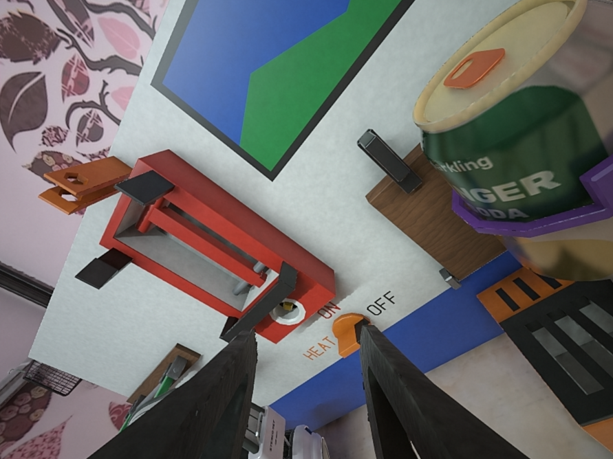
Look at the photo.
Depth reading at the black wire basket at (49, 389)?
48.6 cm.
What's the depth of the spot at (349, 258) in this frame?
21.9 cm.
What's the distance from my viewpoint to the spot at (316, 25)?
14.6 cm.
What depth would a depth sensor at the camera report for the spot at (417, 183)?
15.3 cm.
